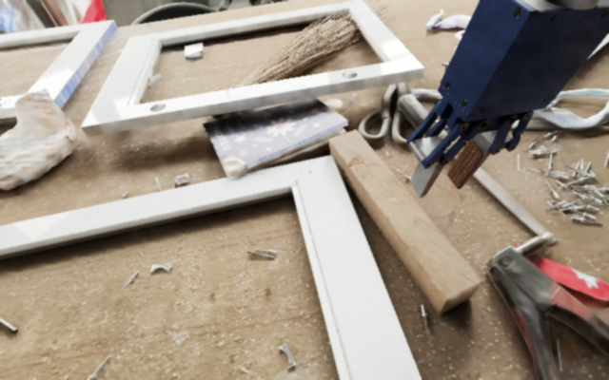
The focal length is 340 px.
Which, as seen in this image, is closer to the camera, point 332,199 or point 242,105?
point 332,199

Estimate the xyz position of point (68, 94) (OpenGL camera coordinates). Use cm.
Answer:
(-49.4, 20.0, -72.0)

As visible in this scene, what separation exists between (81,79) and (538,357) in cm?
94.2

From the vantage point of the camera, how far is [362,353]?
347mm

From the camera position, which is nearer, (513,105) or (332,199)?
(513,105)

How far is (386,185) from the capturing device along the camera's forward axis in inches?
17.93

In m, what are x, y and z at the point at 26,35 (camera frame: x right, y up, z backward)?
(-0.746, 0.415, -0.924)

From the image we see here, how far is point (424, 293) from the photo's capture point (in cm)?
40.0

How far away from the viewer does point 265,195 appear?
0.503m

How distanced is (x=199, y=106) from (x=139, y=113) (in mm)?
104

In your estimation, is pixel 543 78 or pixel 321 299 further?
pixel 321 299

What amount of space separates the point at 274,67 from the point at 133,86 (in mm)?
274

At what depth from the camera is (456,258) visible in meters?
0.381

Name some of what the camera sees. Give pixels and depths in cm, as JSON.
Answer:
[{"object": "purple notebook", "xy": [294, 133], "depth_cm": 56.1}, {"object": "brown wooden block", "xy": [418, 232], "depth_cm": 40.6}]

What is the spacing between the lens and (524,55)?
0.717 ft

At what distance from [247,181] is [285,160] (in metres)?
0.071

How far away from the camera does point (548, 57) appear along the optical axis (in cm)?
22.8

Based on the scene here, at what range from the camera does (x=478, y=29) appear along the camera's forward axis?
228 millimetres
